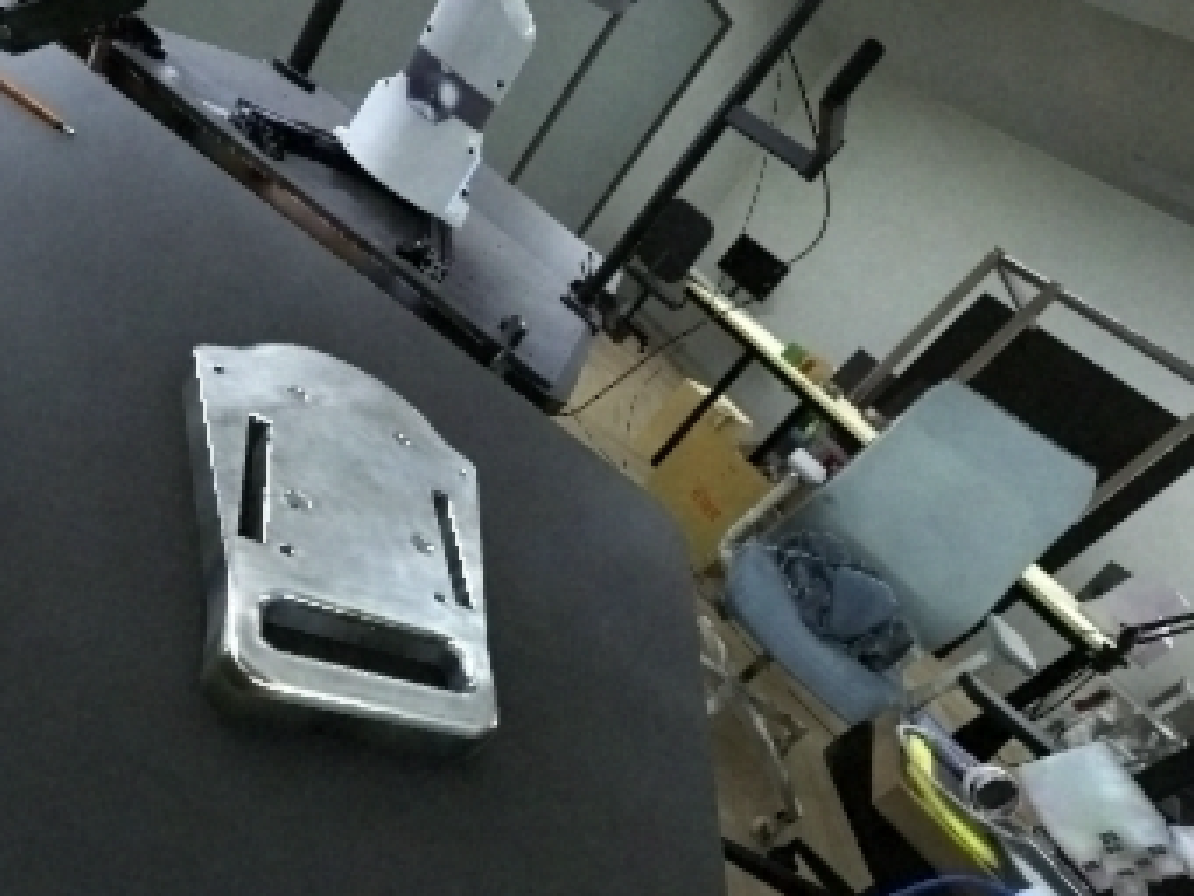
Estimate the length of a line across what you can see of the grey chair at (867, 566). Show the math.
Real span ≈ 66.1 cm
Edges: (794, 452), (949, 692)
Apparent span = √((949 − 794)² + (692 − 452)²) = 286 px
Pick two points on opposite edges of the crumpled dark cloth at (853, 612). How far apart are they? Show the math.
Real span ≈ 37.4 cm
Edges: (791, 535), (895, 664)
Apparent span = √((895 − 791)² + (664 − 535)²) = 166 px
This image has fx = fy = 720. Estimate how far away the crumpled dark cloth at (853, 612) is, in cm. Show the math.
Distance from the camera = focal length × real span ÷ apparent span = 720 × 37.4 ÷ 166 = 162.2 cm
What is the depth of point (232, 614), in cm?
27.0
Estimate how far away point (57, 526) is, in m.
0.277
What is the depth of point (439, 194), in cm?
85.0
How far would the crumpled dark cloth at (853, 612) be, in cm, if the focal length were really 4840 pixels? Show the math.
Distance from the camera = focal length × real span ÷ apparent span = 4840 × 37.4 ÷ 166 = 1090.5 cm
